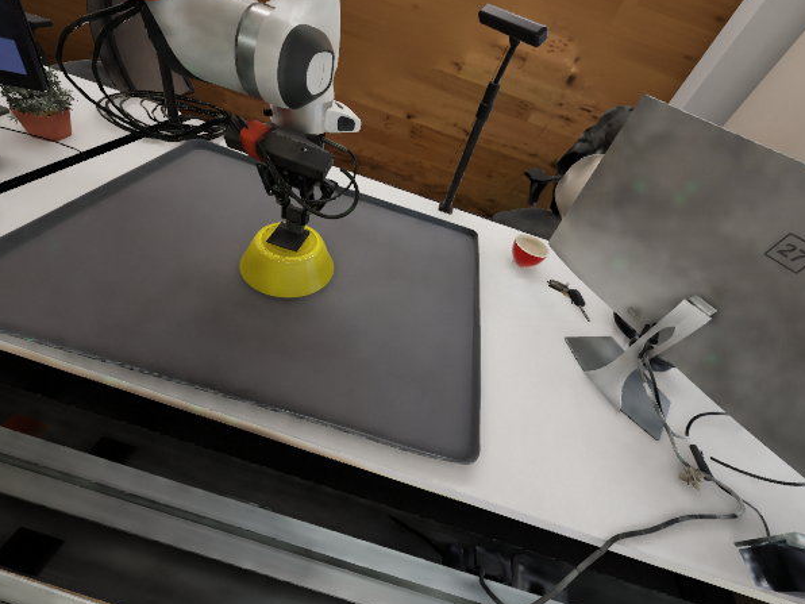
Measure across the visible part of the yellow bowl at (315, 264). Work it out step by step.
True size ≈ 16.7 cm
Edges: (243, 254), (333, 267)
Size in the image = sqrt((333 - 243)^2 + (267 - 254)^2) = 91 px
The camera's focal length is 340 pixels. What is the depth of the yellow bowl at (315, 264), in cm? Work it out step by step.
Distance from the camera = focal length * true size / size in the image = 340 * 16.7 / 91 = 62.4 cm
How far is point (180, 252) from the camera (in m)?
0.630
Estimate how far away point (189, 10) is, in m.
0.336
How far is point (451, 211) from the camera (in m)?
1.018
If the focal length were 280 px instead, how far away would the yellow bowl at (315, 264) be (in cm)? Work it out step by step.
Distance from the camera = focal length * true size / size in the image = 280 * 16.7 / 91 = 51.4 cm
